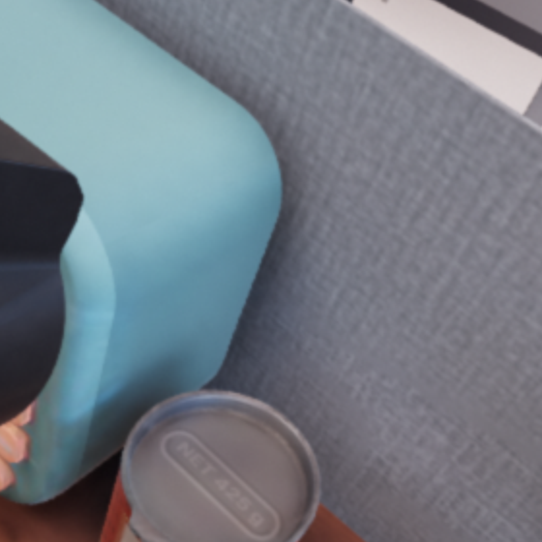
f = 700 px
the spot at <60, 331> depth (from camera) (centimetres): 14.7
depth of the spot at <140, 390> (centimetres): 26.5
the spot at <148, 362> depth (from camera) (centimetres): 25.6
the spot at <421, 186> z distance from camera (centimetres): 24.5
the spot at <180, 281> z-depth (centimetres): 23.8
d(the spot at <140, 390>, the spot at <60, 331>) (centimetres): 12.2
